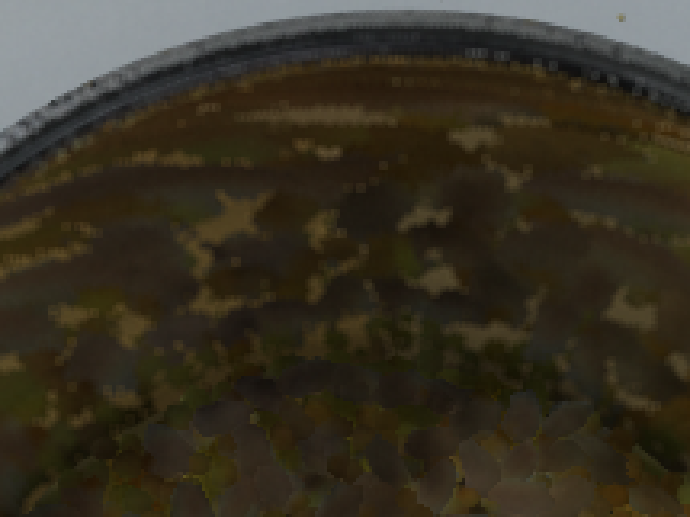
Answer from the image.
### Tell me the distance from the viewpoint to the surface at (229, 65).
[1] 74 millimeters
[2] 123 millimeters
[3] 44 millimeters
[2] 123 millimeters

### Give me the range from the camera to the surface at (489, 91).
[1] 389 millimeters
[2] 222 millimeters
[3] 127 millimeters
[3] 127 millimeters

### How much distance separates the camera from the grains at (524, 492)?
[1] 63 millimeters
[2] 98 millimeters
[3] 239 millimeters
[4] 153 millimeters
[4] 153 millimeters

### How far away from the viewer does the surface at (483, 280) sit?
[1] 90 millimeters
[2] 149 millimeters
[2] 149 millimeters

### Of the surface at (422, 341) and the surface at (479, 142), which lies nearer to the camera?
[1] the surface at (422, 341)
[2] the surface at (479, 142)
[2] the surface at (479, 142)

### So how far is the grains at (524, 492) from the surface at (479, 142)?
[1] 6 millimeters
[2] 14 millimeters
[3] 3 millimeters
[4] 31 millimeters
[4] 31 millimeters

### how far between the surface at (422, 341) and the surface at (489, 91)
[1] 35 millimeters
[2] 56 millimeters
[1] 35 millimeters

